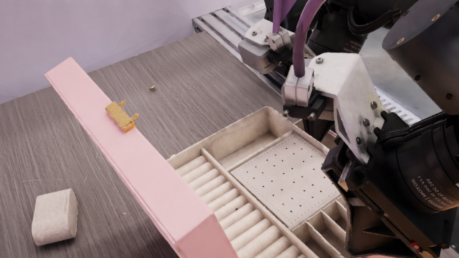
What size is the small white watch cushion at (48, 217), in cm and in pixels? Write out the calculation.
Actual span ≈ 5.8 cm
Edge pixels: (32, 222), (77, 211)
Span in pixels = √((77 - 32)² + (222 - 211)²) = 46 px
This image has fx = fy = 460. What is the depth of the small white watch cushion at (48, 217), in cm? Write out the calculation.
Depth = focal length × actual span / span in pixels = 460 × 5.8 / 46 = 58.0 cm
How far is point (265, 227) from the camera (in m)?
0.463
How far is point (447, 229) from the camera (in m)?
0.329
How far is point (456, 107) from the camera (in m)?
0.248
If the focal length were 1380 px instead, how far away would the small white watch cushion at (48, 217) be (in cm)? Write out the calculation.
Depth = focal length × actual span / span in pixels = 1380 × 5.8 / 46 = 174.0 cm
